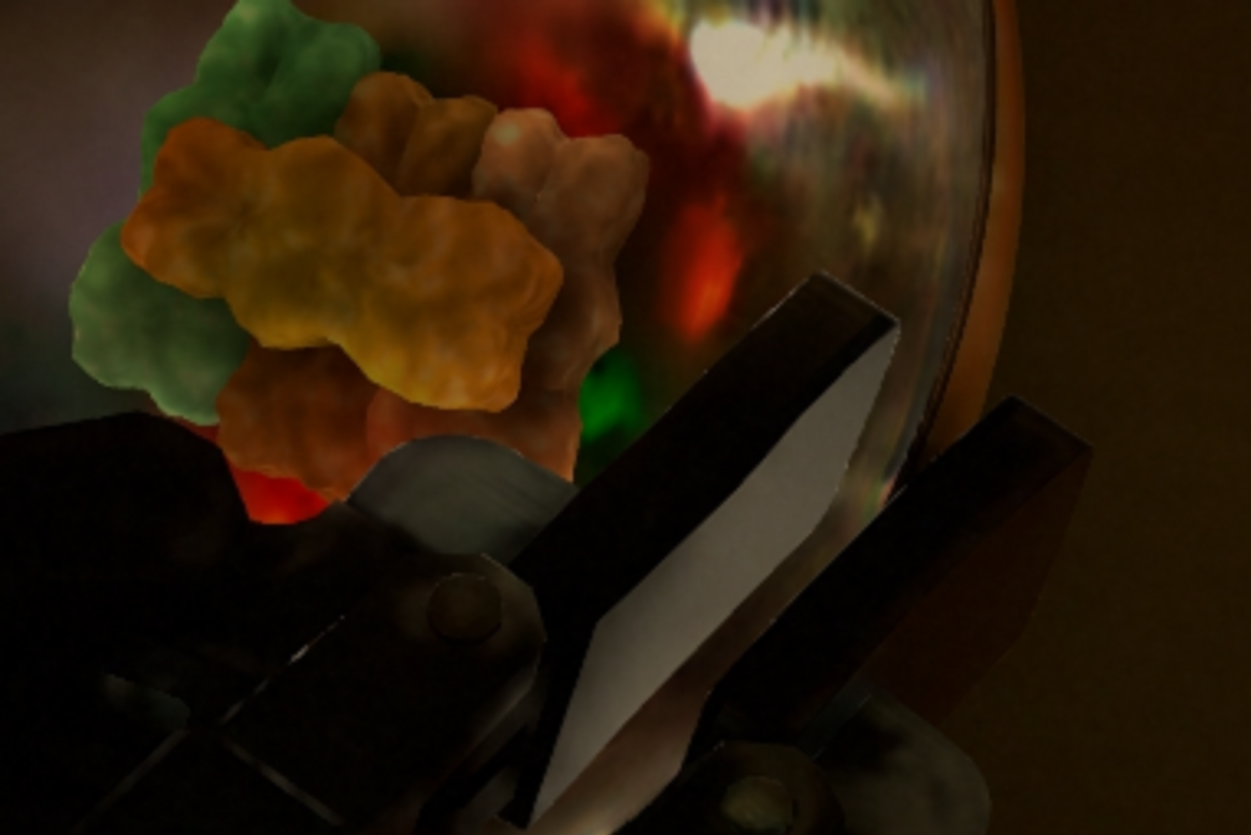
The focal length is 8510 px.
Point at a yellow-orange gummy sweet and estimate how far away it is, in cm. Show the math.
Position in the image: (450, 319)
Opposite edges: (154, 184), (530, 335)
Apparent span = sqrt((530 - 154)^2 + (335 - 184)^2) = 405 px
Actual span: about 3.0 cm
Depth = focal length * actual span / apparent span = 8510 * 3.0 / 405 = 63.0 cm
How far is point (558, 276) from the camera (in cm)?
60.6
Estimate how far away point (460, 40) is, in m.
0.625
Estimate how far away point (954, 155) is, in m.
0.590
